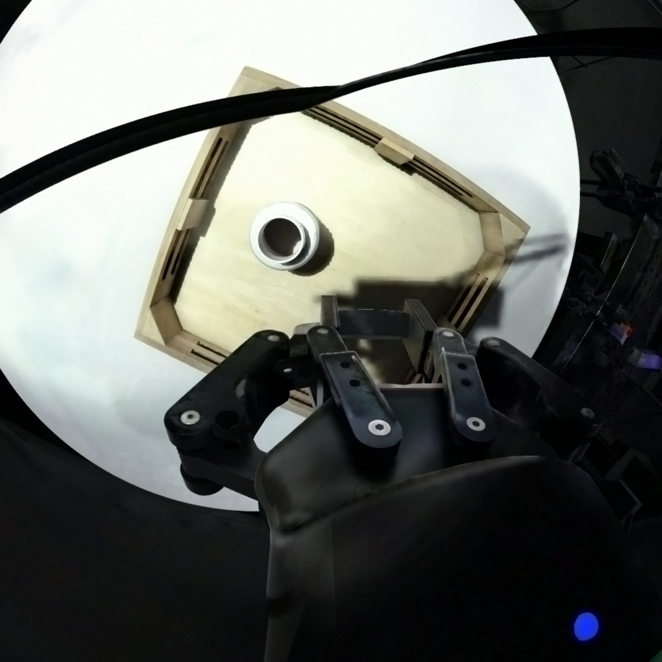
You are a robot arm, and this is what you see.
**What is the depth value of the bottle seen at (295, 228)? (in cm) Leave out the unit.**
32.0

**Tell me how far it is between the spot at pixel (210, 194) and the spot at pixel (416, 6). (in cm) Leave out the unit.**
30.3

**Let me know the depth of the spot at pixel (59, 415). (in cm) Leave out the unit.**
40.5

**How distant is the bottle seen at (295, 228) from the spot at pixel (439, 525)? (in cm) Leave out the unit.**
31.3

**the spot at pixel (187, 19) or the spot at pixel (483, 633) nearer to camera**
spot at pixel (483, 633)

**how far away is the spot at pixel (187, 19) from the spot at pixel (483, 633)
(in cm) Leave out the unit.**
45.2

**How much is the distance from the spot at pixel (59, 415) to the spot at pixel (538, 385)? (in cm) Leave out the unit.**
59.4

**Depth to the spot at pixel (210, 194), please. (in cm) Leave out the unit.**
30.6

